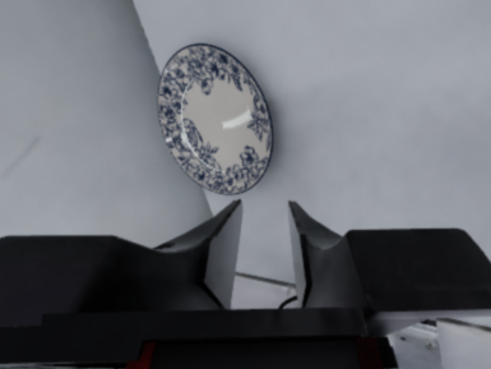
Q: Work out how far left or right the white plate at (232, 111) is from the claw. (in centimetres) Reply in plain English.
A: From here, 5.4 cm to the left.
Q: Along the approach direction, how far is the white plate past the fingertips? (in centimetres) Reply in plain English.
A: Close to 18.9 cm.
Q: Lateral shift needed to align the end effector with the spot at (167, 86)? (in centimetres) Reply in plain English.
A: Should be 16.2 cm to the left.
Q: Along the line the hand is pointing, how far ahead of the fingertips does the spot at (167, 86) lie? (in centimetres) Reply in plain English.
A: Looks like 24.6 cm.
Q: How far does the spot at (166, 83) sit to either side of the jaws? (in centimetres) Reply in plain English.
A: 16.2 cm to the left.
